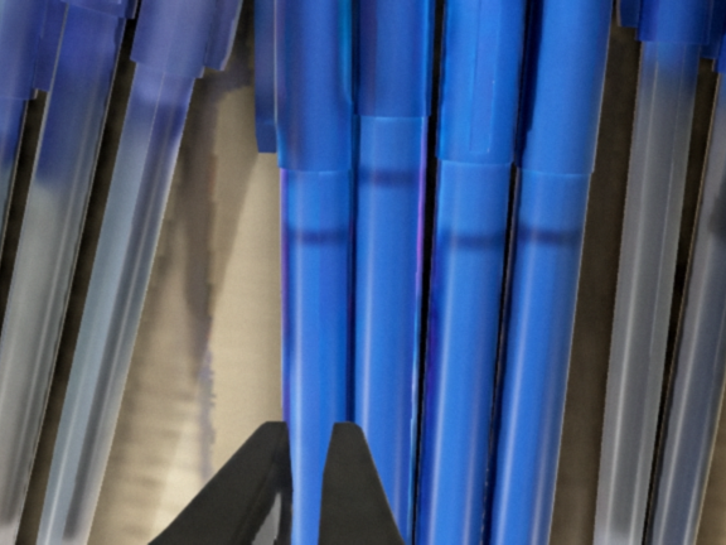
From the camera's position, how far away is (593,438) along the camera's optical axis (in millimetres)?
184

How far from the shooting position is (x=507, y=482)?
174 millimetres

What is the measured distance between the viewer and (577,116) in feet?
0.52

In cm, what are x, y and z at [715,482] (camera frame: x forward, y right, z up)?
(18.5, 6.3, -3.8)

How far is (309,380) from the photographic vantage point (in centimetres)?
16.9

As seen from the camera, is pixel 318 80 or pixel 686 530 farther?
pixel 686 530

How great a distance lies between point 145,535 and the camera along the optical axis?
7.45 inches

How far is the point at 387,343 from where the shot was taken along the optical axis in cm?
16.8

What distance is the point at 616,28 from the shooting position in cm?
16.7

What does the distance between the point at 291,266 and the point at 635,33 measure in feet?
0.21

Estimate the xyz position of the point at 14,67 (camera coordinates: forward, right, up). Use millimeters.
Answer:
(160, -52, 31)

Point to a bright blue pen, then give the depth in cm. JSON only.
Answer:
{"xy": [547, 68], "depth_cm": 15.7}

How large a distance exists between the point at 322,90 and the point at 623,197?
54 mm

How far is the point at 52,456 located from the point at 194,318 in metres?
0.04

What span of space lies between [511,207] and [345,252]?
0.03 m

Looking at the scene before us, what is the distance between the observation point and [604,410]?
182 millimetres
